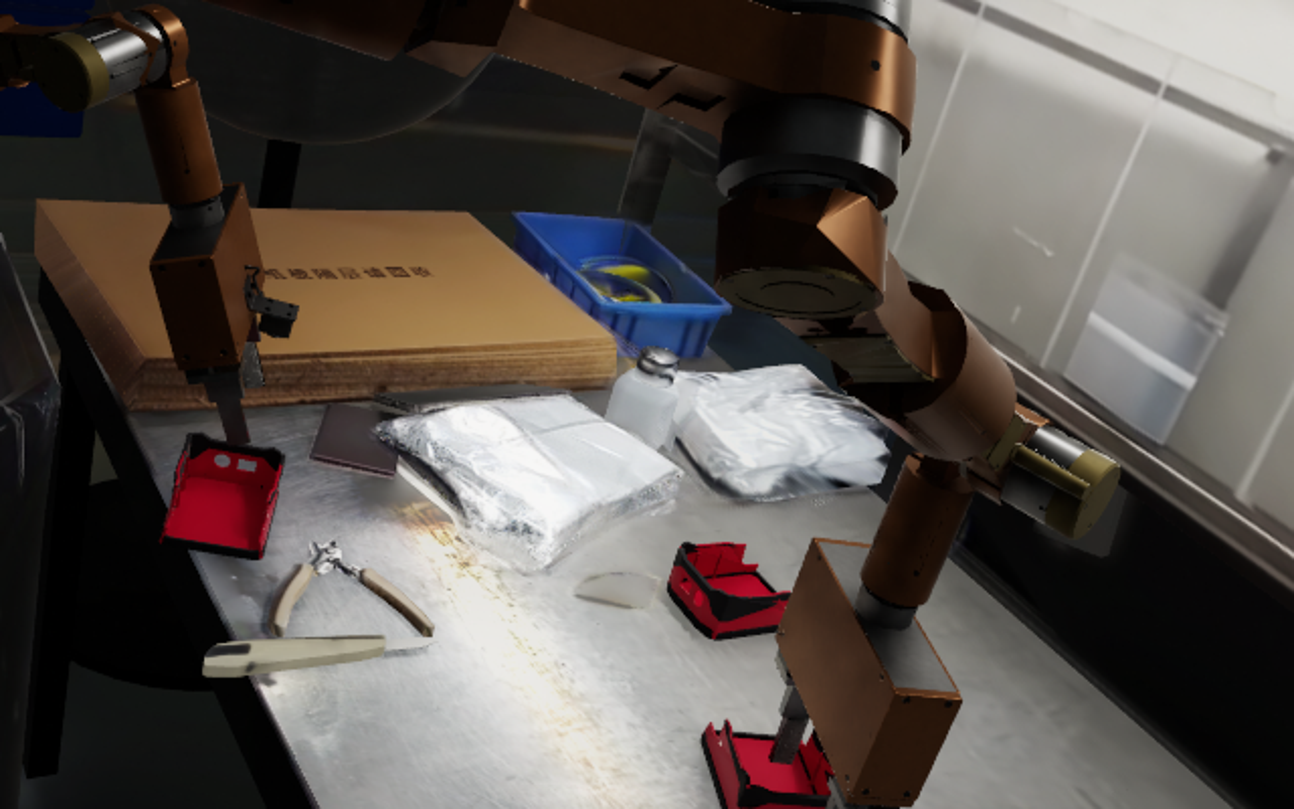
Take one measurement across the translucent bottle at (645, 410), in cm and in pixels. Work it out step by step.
Physical size ≈ 6.3 cm
Endpoints: (610, 396), (671, 420)
Size in the image = sqrt((671 - 610)^2 + (420 - 396)^2) = 66 px
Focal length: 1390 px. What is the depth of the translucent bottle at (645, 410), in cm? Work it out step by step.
Distance = focal length * physical size / size in the image = 1390 * 6.3 / 66 = 132.7 cm
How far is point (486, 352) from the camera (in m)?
1.362
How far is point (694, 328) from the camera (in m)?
1.583
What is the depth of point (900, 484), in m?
0.802
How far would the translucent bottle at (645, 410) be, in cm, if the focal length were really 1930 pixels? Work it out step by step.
Distance = focal length * physical size / size in the image = 1930 * 6.3 / 66 = 184.2 cm
